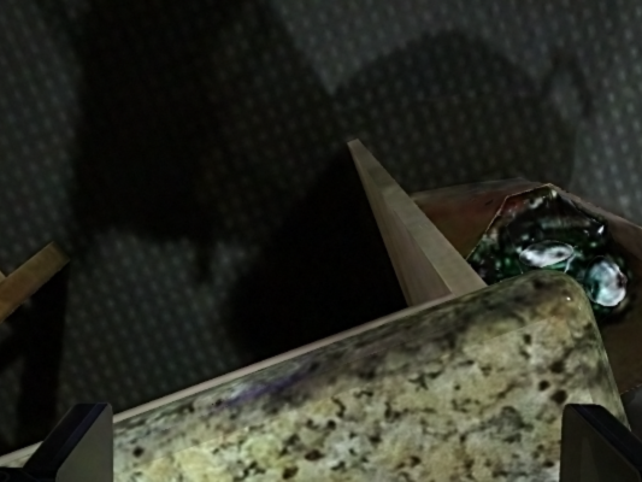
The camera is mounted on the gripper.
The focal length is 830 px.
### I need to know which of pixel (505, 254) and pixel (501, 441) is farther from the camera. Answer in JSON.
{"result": "pixel (505, 254)"}

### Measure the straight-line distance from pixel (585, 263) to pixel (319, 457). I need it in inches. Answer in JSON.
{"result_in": 34.0}

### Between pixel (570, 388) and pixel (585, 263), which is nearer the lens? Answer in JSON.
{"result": "pixel (570, 388)"}

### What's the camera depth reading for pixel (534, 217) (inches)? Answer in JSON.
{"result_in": 44.5}

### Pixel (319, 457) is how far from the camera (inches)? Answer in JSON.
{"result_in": 14.1}

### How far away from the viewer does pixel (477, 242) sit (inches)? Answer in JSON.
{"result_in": 40.9}

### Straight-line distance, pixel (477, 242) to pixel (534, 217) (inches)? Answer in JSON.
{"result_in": 5.4}

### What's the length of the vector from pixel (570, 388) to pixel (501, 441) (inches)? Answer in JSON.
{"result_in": 1.5}

